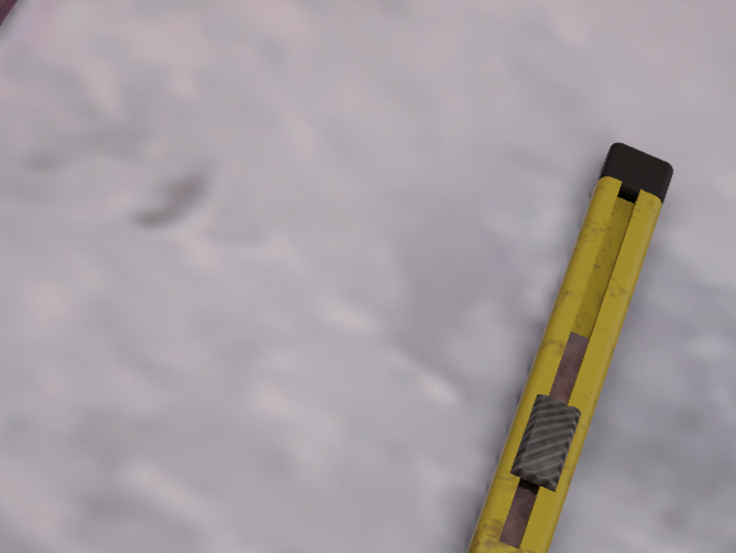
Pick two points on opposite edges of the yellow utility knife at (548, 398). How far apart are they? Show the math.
Real size ~ 1.4 cm
Endpoints: (523, 390), (593, 414)
Size in the image = sqrt((593 - 523)**2 + (414 - 390)**2) = 74 px
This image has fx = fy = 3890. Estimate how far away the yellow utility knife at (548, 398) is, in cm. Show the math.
Distance from the camera = focal length * real size / size in the image = 3890 * 1.4 / 74 = 73.6 cm
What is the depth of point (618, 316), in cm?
74.6
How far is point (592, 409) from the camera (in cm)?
72.9
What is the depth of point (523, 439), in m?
0.716
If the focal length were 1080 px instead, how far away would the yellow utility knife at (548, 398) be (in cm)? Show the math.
Distance from the camera = focal length * real size / size in the image = 1080 * 1.4 / 74 = 20.4 cm
